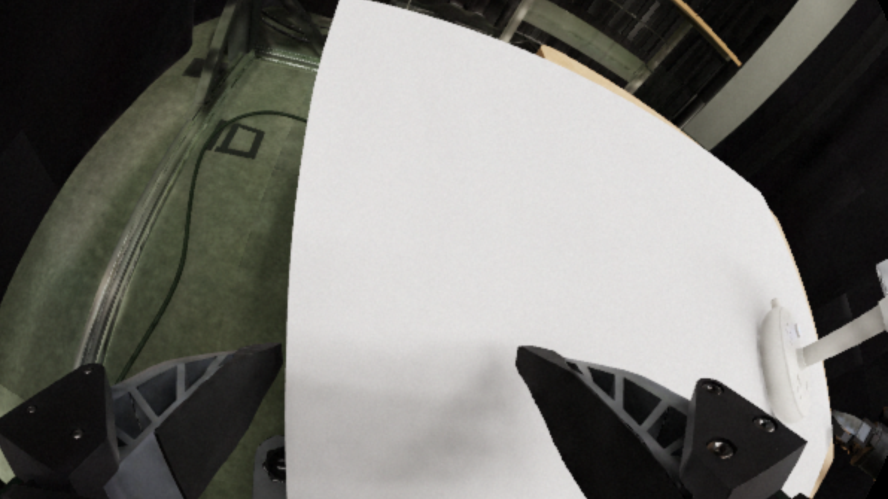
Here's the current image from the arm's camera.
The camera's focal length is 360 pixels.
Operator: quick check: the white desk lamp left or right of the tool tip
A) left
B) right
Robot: B) right
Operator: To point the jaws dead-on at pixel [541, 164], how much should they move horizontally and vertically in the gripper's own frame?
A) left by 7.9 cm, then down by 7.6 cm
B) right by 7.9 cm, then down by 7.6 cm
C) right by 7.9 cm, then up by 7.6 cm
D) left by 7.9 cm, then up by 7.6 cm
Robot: C) right by 7.9 cm, then up by 7.6 cm
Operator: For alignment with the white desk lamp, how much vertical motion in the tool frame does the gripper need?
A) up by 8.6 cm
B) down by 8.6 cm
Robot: B) down by 8.6 cm
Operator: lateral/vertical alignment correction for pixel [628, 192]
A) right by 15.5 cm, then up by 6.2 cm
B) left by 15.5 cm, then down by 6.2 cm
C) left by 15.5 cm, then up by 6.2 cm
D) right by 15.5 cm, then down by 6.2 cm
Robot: A) right by 15.5 cm, then up by 6.2 cm
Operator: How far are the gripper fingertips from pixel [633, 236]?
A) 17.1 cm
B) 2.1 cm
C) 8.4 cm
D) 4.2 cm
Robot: A) 17.1 cm
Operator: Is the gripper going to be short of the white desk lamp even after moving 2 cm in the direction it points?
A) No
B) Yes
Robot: B) Yes
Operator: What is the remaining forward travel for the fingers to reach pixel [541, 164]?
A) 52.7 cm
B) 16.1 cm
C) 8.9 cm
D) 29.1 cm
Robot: C) 8.9 cm
